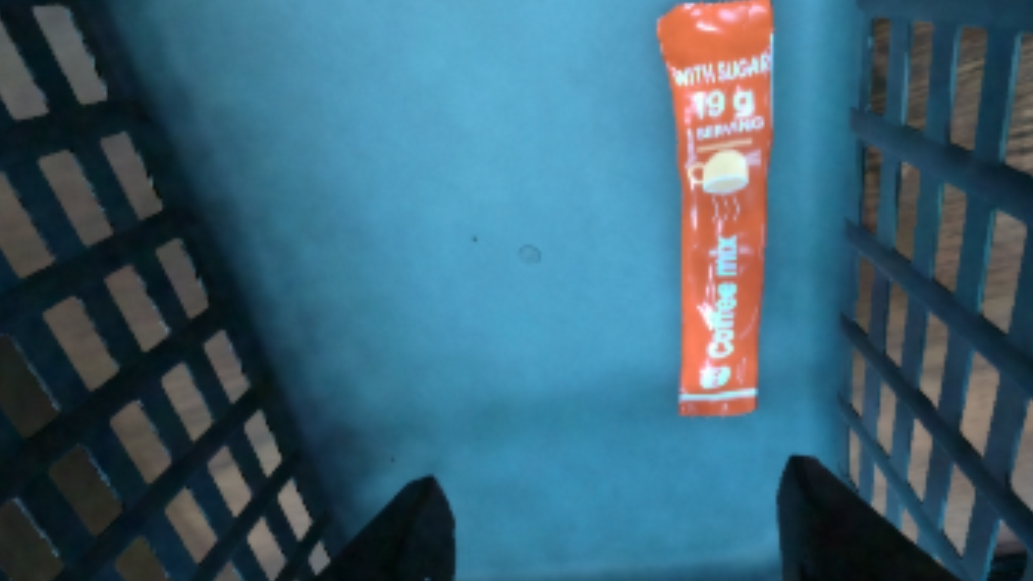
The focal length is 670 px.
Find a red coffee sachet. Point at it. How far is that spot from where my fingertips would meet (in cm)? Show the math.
Where the fingertips would meet: at (607, 499), depth ~ 10.3 cm
Red coffee sachet: at (716, 331), depth ~ 25.4 cm
Forward = object depth - fingertip depth = 25.4 - 10.3 = 15.1 cm
Right of the fingertips ~ 4.4 cm
Down from the fingertips ~ -3.2 cm
Total distance = sqrt(forward**2 + right**2 + down**2) = sqrt(15.1**2 + 4.4**2 + (-3.2)**2) = 16.1 cm
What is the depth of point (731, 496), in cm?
31.2
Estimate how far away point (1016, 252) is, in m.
0.275
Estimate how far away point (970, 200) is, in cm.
15.7
